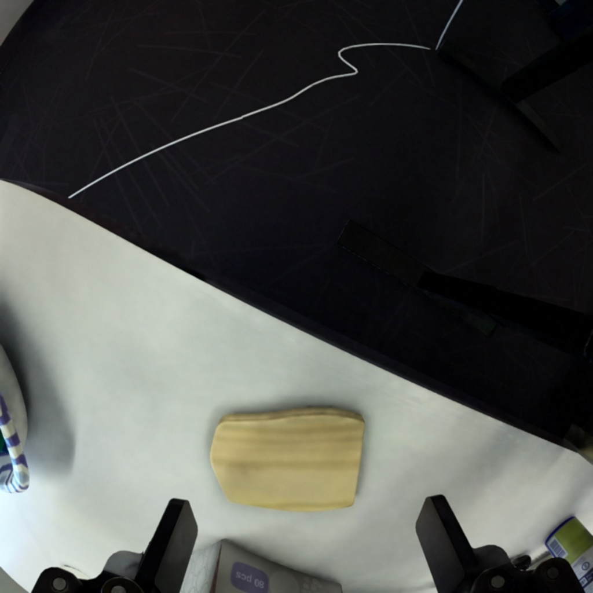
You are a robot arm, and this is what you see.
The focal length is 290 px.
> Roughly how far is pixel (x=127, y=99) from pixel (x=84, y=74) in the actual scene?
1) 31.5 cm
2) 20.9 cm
1
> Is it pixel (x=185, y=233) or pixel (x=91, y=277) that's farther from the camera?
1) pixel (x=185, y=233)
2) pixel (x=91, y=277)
1
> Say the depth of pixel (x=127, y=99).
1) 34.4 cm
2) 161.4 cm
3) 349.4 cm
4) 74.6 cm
4
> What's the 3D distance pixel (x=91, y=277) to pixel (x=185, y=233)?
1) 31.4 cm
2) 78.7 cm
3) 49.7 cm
2
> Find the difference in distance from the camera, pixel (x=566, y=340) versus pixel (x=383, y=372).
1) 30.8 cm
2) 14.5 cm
2
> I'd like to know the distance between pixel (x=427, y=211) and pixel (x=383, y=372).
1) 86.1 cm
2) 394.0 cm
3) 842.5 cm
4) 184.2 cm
1
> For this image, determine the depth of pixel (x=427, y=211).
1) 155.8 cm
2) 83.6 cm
2
